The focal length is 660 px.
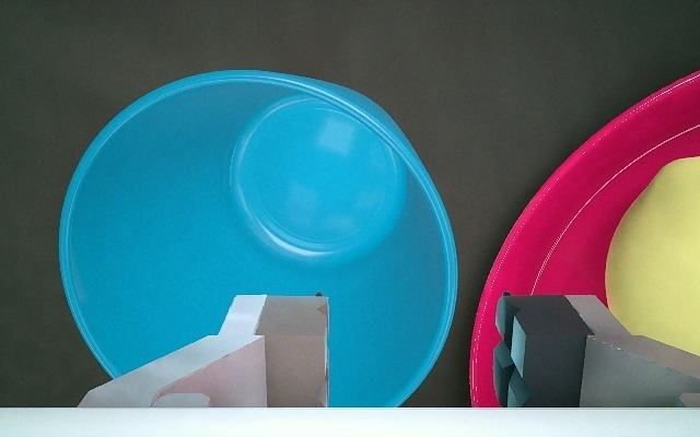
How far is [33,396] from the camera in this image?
0.243m

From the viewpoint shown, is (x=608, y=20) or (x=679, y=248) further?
(x=608, y=20)

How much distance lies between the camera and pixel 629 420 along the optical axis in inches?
2.15

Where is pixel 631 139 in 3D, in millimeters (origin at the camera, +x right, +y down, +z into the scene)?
(78, -22, 183)

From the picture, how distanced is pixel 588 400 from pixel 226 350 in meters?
0.049

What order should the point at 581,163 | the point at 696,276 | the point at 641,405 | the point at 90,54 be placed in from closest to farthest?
the point at 641,405, the point at 696,276, the point at 581,163, the point at 90,54

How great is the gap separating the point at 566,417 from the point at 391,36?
154 millimetres

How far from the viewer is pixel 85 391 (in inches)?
9.46

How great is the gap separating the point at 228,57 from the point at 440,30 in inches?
2.50

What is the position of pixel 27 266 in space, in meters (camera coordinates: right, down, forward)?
(-0.111, 0.016, 0.228)

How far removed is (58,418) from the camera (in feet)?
0.180

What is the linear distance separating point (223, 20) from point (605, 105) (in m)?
0.114

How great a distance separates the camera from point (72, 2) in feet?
0.656

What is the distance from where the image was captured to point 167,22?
19.9 cm

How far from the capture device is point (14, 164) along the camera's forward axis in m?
0.218

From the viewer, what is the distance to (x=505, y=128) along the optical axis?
196mm

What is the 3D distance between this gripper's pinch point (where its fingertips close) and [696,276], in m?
0.073

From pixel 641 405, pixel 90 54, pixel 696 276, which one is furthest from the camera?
pixel 90 54

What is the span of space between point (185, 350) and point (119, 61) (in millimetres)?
145

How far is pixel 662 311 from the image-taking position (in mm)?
149

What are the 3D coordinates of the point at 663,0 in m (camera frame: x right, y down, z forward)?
(0.086, -0.060, 0.182)

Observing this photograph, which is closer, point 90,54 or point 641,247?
point 641,247

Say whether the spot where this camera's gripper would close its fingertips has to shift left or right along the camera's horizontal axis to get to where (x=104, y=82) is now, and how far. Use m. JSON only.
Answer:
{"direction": "left", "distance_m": 0.086}

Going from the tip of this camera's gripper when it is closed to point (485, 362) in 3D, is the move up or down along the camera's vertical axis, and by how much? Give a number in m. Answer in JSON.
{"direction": "down", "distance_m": 0.024}

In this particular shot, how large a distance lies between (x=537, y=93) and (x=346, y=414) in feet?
0.513

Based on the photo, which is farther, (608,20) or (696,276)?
(608,20)

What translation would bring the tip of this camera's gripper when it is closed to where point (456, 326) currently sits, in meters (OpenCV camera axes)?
(0.025, 0.016, 0.107)
